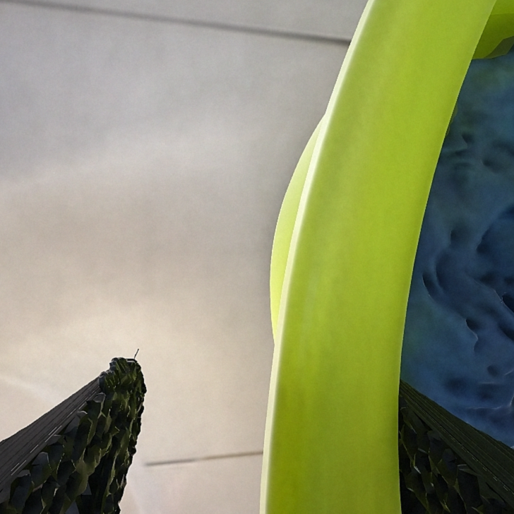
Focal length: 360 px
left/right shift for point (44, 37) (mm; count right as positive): -123
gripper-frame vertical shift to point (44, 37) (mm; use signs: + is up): 100
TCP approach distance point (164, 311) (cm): 13
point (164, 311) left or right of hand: left
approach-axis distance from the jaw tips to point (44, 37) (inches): 7
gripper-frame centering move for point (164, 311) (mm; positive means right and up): [-55, -68]
